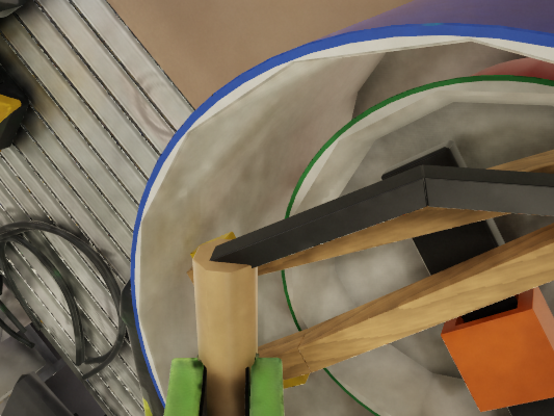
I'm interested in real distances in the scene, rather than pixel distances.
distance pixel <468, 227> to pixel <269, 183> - 2.9 inches
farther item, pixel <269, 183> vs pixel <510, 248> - pixel <269, 183>
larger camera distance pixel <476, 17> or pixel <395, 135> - pixel <395, 135>
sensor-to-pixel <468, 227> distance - 5.5 inches
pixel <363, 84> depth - 9.2 inches
